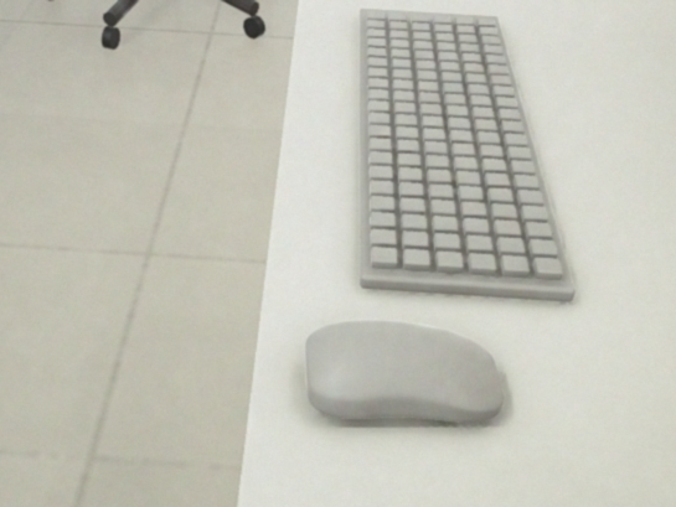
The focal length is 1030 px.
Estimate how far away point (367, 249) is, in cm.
60.9
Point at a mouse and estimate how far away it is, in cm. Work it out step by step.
Pixel: (378, 362)
Opposite edges: (303, 367), (498, 373)
Size in the image = sqrt((498 - 303)**2 + (373 - 367)**2) = 195 px
True size ~ 9.9 cm
Depth = focal length * true size / size in the image = 1030 * 9.9 / 195 = 52.3 cm
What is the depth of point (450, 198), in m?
0.65
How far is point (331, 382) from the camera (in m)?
0.49
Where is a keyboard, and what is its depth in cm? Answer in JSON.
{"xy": [479, 195], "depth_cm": 65.2}
